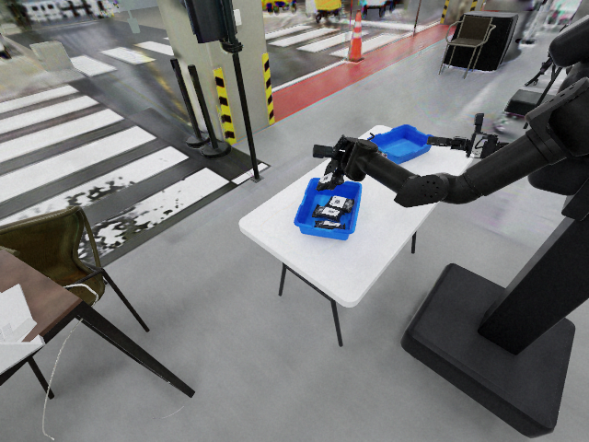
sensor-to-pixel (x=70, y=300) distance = 71 centimetres
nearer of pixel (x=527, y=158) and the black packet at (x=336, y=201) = pixel (x=527, y=158)
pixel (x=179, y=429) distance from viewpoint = 129 centimetres
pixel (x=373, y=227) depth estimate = 114 centimetres
